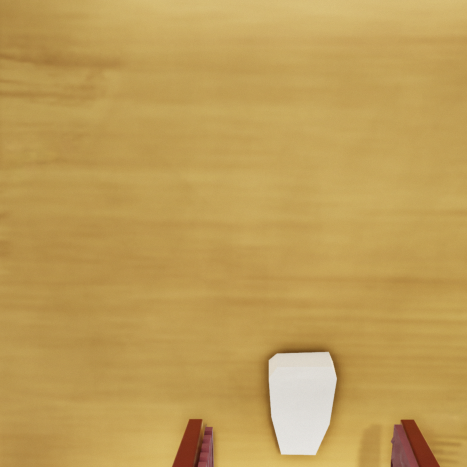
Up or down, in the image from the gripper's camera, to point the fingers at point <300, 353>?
In this camera frame, the fingers aim at point <300, 353> once they move up.
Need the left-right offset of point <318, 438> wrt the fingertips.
The side-to-side move that centers the gripper on point <318, 438> is 0.7 cm to the right.
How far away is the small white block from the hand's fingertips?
The small white block lies roughly 2.0 cm from the fingertips.
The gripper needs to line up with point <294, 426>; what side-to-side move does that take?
The horizontal offset in the image from the tool tip to point <294, 426> is 0.1 cm to the left.
